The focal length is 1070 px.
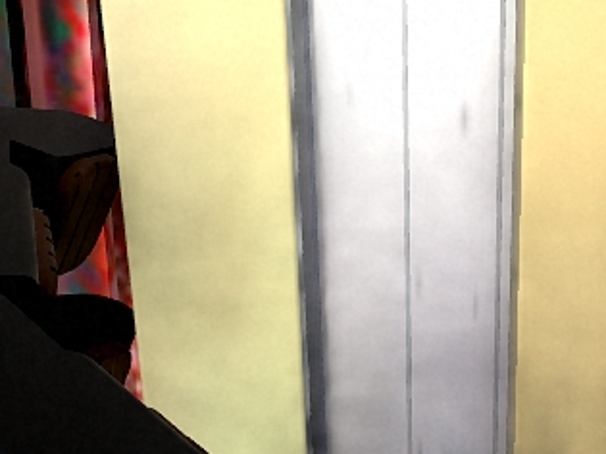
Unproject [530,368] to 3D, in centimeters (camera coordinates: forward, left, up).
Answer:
(15.4, -3.3, -2.1)

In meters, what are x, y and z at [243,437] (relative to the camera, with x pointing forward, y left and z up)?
(0.161, 0.009, -0.031)

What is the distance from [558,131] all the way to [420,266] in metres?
0.030

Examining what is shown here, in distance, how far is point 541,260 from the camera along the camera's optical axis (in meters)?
0.148

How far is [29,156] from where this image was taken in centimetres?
13.9

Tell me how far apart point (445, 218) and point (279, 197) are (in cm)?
2.5

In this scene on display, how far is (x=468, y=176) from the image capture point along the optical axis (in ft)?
0.494

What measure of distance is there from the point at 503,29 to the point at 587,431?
61 mm

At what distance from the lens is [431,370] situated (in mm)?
163

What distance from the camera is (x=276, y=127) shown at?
143mm

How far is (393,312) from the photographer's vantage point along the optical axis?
15.9 centimetres

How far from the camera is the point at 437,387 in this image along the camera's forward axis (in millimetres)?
164

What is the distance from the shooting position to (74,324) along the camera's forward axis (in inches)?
6.28

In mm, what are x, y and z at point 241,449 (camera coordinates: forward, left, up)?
(162, 9, -33)

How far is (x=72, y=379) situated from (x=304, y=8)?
71mm

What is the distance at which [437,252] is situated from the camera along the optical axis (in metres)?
0.155

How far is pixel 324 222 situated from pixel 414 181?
1.4 cm

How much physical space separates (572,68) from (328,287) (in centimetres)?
4.8
